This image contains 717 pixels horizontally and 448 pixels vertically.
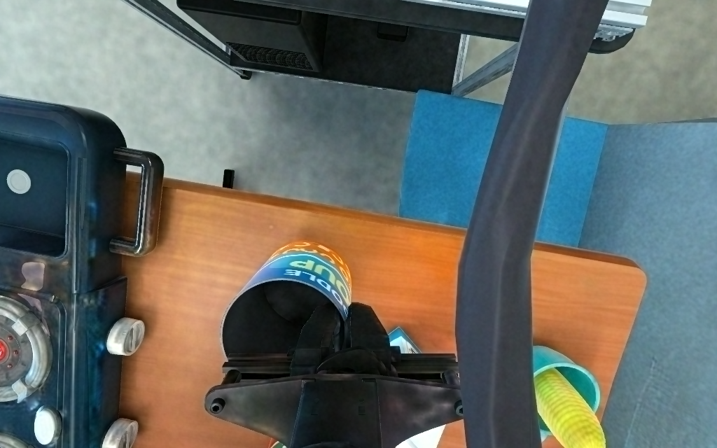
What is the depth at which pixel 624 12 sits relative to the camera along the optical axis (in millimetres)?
266

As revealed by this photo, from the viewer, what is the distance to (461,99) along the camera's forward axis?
0.466 m

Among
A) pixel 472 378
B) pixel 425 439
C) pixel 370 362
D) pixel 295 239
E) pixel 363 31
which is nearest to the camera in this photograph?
pixel 472 378

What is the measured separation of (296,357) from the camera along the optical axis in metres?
0.152

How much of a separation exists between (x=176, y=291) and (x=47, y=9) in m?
0.983

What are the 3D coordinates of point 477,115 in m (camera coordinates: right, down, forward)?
(0.147, -0.134, 0.469)

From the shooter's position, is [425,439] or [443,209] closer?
[425,439]

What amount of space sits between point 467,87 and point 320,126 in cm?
39.6

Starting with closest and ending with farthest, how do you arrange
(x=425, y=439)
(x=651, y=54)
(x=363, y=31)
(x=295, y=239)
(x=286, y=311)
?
1. (x=425, y=439)
2. (x=286, y=311)
3. (x=295, y=239)
4. (x=363, y=31)
5. (x=651, y=54)

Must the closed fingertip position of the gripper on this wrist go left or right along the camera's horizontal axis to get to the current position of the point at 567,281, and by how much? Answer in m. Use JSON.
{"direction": "right", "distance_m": 0.176}

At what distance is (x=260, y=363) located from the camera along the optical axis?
0.159m

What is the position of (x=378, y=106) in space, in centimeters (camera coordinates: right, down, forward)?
(4.9, -28.5, 92.2)

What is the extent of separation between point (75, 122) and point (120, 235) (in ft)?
0.291

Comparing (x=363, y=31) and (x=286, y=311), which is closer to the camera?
(x=286, y=311)

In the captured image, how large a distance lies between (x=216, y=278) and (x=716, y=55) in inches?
47.97

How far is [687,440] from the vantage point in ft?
1.220

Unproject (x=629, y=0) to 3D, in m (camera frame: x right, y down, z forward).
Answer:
(0.189, -0.156, 0.264)

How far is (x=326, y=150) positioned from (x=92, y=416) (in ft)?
2.434

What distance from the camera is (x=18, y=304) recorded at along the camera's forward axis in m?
0.263

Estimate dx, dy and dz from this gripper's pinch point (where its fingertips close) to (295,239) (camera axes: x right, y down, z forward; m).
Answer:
(-0.043, -0.040, 0.099)

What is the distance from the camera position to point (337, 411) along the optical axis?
0.123 m

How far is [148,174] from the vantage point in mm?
269

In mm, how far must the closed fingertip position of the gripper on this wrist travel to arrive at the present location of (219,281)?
149

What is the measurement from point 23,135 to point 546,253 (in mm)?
378

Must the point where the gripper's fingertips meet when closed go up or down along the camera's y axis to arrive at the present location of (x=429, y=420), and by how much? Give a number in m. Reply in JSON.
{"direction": "down", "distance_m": 0.021}

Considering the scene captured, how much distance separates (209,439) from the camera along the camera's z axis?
0.333 meters

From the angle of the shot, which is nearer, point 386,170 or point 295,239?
point 295,239
